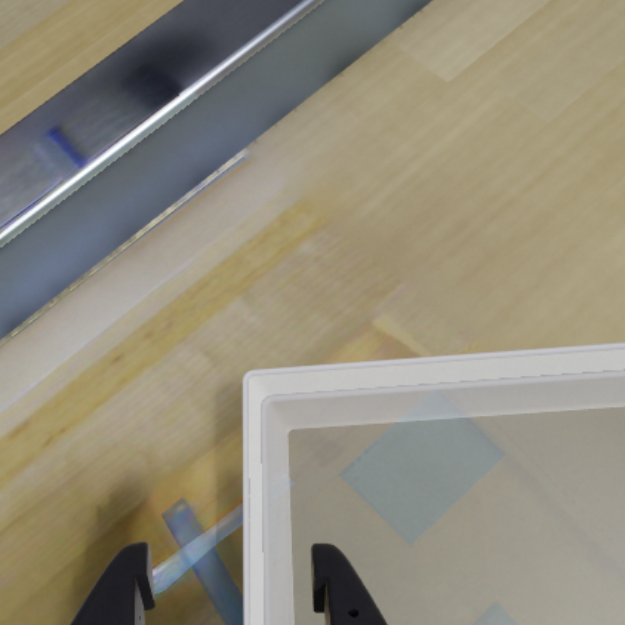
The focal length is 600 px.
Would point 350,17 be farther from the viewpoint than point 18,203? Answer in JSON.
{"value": true}
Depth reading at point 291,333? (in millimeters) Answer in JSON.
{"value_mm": 251}
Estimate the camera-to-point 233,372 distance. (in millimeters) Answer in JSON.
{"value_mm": 246}
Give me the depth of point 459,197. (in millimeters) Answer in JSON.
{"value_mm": 269}
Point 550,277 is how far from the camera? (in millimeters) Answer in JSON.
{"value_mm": 249}
